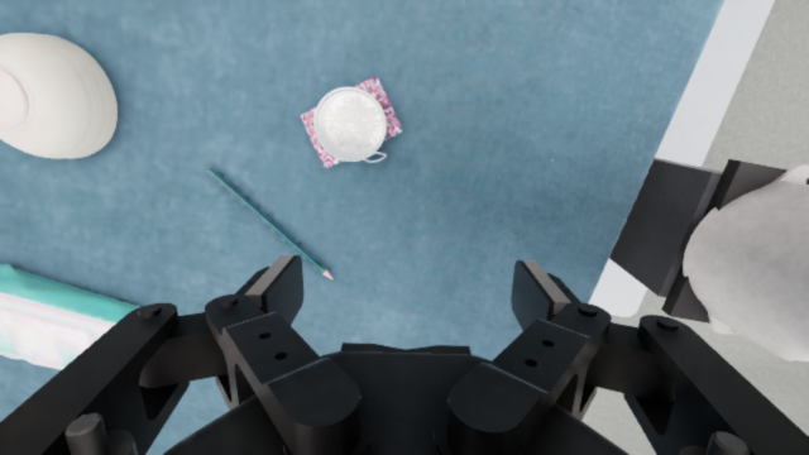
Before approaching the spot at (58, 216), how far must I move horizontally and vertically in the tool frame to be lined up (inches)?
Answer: 14.8 inches to the left; 1.6 inches down
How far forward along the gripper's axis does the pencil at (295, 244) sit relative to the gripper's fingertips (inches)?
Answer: 8.9 inches
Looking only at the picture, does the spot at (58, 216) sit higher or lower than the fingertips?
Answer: higher
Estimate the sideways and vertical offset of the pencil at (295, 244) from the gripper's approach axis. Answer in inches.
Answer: 4.8 inches to the left; 2.7 inches down
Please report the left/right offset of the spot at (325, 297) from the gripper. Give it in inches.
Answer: 3.7 inches to the left
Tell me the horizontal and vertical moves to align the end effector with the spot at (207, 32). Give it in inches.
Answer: 7.3 inches to the left; 5.4 inches up
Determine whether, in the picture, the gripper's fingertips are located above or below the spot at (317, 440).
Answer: above
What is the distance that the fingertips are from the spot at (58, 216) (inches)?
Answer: 17.5 inches
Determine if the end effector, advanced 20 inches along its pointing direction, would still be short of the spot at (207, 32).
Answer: no
